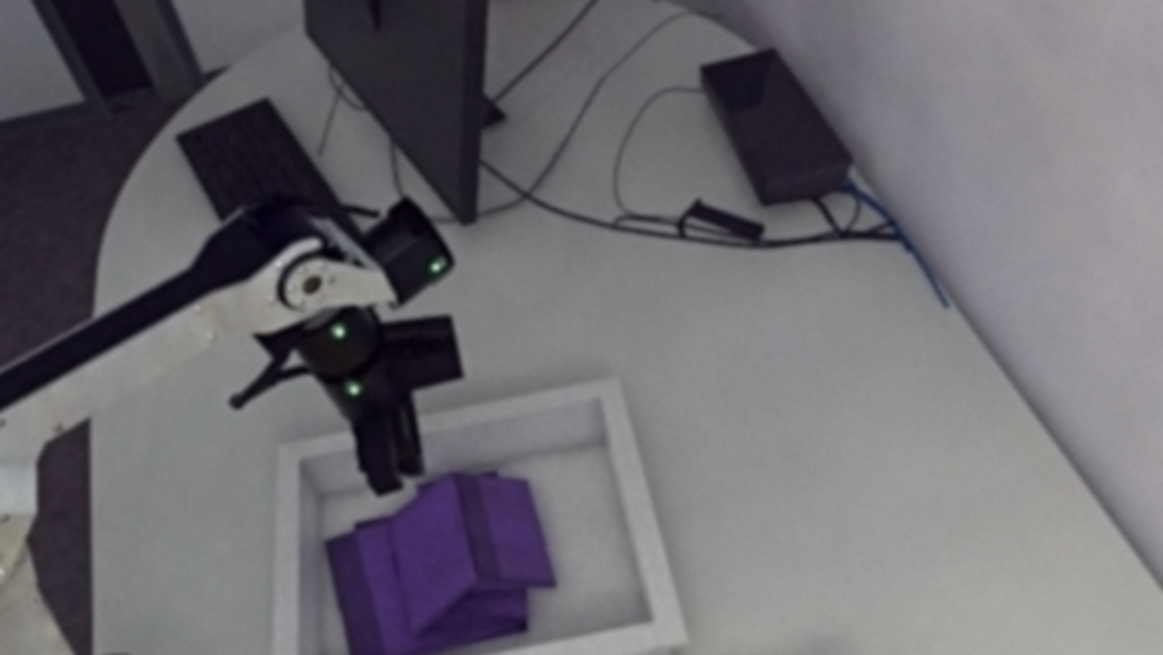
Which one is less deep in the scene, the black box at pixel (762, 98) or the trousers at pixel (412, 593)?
trousers
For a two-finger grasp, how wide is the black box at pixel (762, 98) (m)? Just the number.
0.119
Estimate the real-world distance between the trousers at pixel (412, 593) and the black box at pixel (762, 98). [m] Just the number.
0.775
